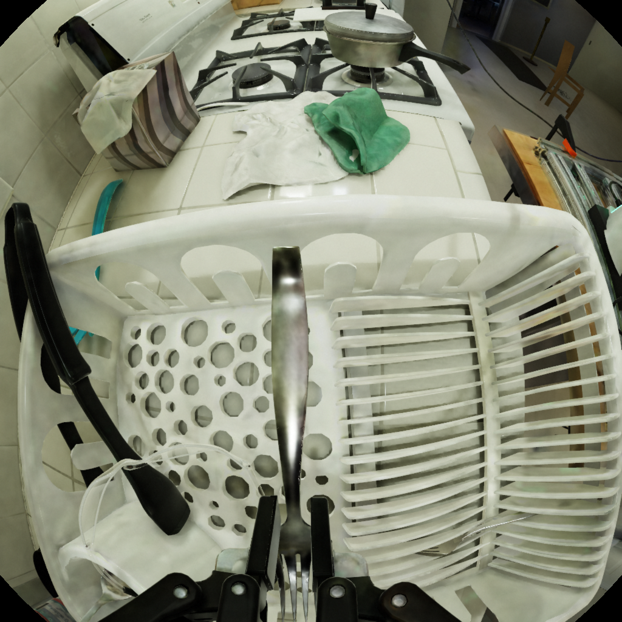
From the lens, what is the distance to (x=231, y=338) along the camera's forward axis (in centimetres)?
22.9

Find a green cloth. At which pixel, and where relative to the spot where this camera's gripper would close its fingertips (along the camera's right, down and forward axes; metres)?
(379, 133), offset (0.096, -0.315, 0.209)

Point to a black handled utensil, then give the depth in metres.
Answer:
(27, 257), 0.125 metres

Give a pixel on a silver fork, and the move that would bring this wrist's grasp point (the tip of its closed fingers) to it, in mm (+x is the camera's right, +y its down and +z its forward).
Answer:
(282,333), offset (-5, -75, 19)

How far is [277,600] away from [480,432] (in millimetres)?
239

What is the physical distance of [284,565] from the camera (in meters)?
0.170

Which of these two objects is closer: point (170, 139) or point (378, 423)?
point (378, 423)

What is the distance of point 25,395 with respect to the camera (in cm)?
11.9

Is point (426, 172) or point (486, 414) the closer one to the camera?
point (486, 414)

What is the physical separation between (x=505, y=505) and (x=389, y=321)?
20.3 cm

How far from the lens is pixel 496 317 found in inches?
8.37

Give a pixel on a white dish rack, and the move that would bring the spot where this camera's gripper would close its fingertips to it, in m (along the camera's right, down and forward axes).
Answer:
(508, 278), offset (0.182, -0.113, 0.106)

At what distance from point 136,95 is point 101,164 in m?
0.215

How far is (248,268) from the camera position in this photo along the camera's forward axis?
26.2 centimetres

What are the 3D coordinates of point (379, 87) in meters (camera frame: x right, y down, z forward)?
(0.127, -0.412, 0.394)

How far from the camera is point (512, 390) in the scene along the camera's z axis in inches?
8.48

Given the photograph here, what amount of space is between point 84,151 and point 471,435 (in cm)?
66.1

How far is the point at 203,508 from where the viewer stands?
187mm

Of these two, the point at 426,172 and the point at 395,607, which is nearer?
the point at 395,607

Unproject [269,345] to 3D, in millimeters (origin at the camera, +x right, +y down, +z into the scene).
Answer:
(-33, 28, 227)

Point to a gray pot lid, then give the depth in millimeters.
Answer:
(399, 31), 272 millimeters

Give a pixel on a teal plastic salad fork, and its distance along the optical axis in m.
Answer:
(102, 206), 0.279 m

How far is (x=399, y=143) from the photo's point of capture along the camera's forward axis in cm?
30.2
